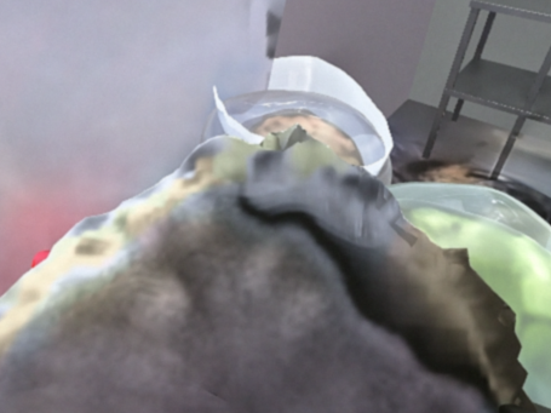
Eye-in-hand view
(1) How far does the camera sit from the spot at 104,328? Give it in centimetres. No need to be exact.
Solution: about 5 centimetres
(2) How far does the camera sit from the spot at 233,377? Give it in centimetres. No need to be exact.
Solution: about 5 centimetres
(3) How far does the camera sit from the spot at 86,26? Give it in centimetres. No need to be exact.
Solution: about 27 centimetres
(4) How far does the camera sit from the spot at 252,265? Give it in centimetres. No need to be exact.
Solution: about 6 centimetres
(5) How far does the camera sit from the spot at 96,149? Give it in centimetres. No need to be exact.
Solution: about 32 centimetres
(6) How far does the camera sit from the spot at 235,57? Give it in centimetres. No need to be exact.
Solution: about 42 centimetres
